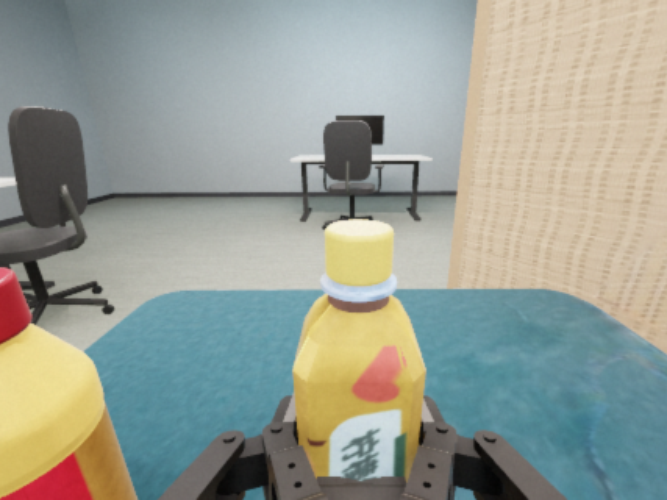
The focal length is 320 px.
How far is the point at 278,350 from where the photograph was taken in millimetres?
385

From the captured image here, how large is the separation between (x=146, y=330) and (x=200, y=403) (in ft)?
0.582

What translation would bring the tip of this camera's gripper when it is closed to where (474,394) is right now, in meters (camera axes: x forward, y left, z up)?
(0.130, -0.126, -0.056)

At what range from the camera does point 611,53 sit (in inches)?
20.15

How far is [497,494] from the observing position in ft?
0.400

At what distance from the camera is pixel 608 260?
573mm

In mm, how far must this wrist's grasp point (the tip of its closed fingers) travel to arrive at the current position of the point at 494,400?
196

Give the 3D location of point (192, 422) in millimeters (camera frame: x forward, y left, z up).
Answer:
(293, 125, -155)

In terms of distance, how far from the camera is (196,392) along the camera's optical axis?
327 millimetres

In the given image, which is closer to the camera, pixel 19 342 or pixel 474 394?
pixel 19 342

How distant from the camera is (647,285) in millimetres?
533

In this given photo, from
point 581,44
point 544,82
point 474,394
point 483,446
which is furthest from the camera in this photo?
point 544,82

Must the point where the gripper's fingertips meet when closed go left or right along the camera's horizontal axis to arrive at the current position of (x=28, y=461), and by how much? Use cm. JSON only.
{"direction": "left", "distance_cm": 12.1}

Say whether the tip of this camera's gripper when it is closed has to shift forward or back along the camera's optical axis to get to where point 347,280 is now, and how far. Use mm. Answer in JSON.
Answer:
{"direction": "back", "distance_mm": 50}

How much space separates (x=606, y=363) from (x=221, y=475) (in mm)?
415

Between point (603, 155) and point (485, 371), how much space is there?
48.8cm

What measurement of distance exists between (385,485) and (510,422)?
232 mm

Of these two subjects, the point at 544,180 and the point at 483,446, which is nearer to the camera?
the point at 483,446

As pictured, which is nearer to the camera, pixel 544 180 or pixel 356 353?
pixel 356 353

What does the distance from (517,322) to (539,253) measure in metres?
0.332

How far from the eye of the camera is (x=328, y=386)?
128 mm

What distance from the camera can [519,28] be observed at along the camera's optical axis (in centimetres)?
61.7

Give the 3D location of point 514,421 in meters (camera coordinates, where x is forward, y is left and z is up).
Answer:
(0.277, -0.163, -0.153)

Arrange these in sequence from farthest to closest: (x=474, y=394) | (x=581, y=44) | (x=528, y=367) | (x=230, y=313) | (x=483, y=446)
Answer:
(x=581, y=44) → (x=230, y=313) → (x=528, y=367) → (x=474, y=394) → (x=483, y=446)

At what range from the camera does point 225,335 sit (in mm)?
420

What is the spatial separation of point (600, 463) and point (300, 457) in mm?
269

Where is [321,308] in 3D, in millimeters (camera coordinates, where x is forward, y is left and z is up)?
(143, 5, -26)
